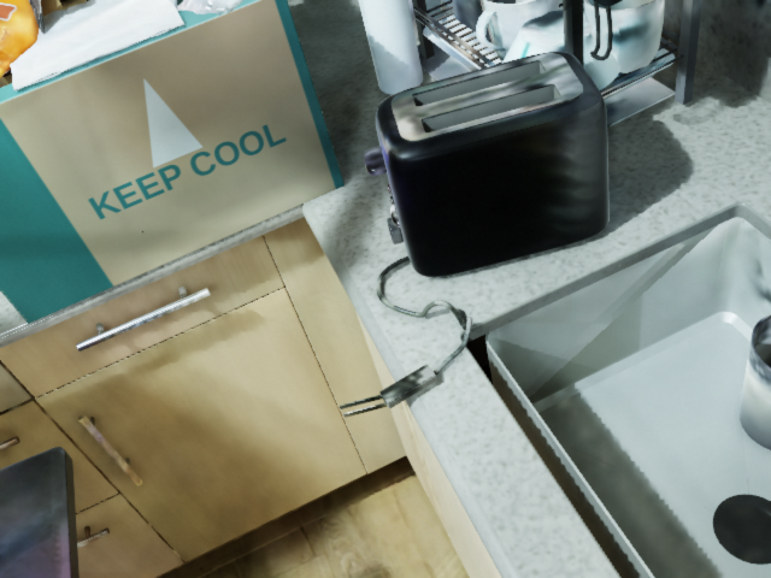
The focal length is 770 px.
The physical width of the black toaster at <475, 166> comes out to 24 cm.
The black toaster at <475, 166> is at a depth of 83 cm.
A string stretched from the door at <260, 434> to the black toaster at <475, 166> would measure 79 cm.
